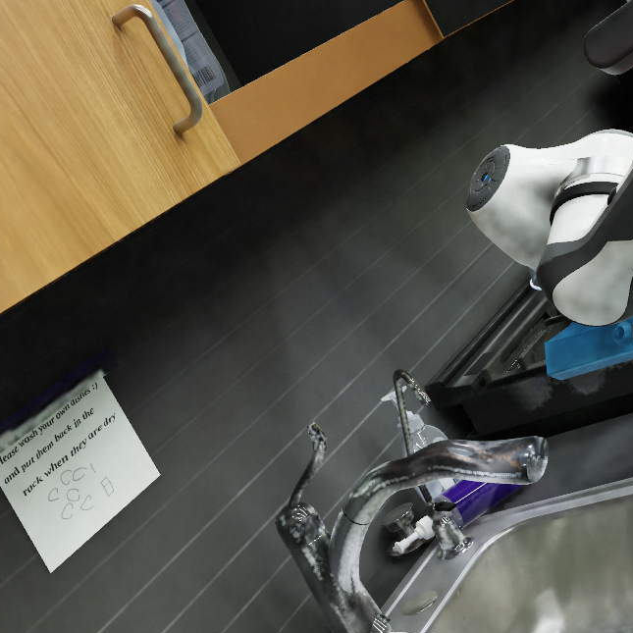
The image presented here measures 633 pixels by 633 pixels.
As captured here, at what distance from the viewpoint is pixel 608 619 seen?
1.426m

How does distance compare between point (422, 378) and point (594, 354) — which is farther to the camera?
point (422, 378)

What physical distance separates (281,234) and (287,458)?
0.946 ft

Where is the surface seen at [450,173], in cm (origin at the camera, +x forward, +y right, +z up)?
(196.3, 20.1, 21.3)

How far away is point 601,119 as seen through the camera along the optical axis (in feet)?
7.963

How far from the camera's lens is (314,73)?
1.276m

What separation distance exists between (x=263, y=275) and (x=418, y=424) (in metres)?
0.258

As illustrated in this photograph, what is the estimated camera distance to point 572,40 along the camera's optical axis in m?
2.435

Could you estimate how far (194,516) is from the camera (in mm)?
1364

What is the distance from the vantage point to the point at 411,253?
5.964 ft

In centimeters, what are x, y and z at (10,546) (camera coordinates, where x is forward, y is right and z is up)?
(118.5, -27.6, -20.7)

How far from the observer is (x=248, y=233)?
5.148 feet

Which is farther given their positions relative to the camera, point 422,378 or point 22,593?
point 422,378

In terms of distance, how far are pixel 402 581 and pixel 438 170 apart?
0.698 meters

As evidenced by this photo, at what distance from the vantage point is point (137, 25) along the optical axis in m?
1.075

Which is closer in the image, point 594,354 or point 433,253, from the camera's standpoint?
point 594,354

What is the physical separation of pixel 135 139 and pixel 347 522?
0.433 meters

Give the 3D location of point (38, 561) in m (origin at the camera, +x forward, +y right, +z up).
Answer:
(1.202, -0.254, -0.224)

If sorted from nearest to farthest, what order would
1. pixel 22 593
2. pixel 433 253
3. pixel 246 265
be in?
1. pixel 22 593
2. pixel 246 265
3. pixel 433 253

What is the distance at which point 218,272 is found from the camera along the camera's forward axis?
1507 mm

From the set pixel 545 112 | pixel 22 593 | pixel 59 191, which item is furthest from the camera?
pixel 545 112

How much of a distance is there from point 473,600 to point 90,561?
0.423 metres

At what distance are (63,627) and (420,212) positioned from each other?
0.880m
